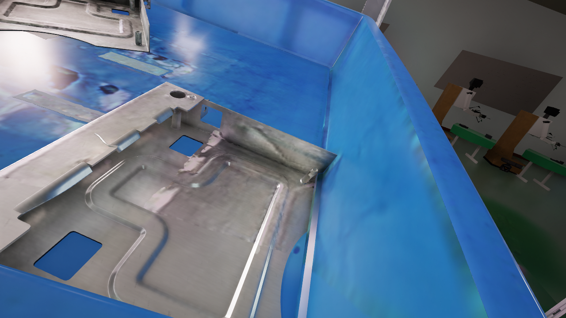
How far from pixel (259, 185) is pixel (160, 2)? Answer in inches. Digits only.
12.0
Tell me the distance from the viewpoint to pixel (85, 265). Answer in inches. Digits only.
3.7
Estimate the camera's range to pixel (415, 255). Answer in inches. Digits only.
2.5
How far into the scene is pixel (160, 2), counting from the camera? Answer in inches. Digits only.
13.0
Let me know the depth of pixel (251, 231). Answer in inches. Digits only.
4.9
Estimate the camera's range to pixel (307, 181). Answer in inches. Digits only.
6.2
